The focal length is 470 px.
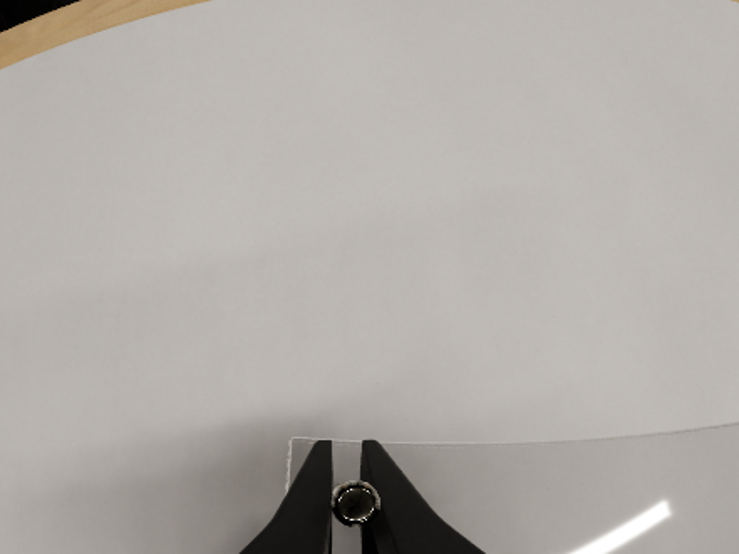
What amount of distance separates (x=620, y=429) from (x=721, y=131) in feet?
0.583

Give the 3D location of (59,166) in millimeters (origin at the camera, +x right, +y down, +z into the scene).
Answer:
(-121, -44, 153)

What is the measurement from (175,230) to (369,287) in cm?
6.6

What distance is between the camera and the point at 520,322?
141 millimetres

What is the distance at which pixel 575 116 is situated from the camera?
18.2 cm

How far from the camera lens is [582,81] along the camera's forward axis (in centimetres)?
19.4

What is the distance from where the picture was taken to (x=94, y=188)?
0.491ft

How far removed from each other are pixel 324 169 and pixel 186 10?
0.129 m

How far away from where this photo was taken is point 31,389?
0.118 metres

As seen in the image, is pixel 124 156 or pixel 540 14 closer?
pixel 124 156

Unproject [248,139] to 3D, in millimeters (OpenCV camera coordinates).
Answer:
(-43, -50, 163)

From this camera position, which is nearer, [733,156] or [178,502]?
[178,502]

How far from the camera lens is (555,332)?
0.140 meters

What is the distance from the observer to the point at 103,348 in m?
0.126

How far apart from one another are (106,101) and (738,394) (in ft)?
0.914

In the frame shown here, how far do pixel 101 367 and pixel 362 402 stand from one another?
0.259ft

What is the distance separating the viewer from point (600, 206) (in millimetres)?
163

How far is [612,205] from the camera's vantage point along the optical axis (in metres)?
0.164

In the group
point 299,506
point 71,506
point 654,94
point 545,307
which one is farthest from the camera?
point 654,94

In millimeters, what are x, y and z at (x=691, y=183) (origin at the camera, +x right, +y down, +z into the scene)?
(145, -41, 174)

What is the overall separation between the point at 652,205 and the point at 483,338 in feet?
0.322

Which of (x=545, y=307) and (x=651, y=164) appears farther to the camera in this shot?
(x=651, y=164)

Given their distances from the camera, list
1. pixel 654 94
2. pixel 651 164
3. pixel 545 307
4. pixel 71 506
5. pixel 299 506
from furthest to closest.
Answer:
pixel 654 94, pixel 651 164, pixel 545 307, pixel 71 506, pixel 299 506
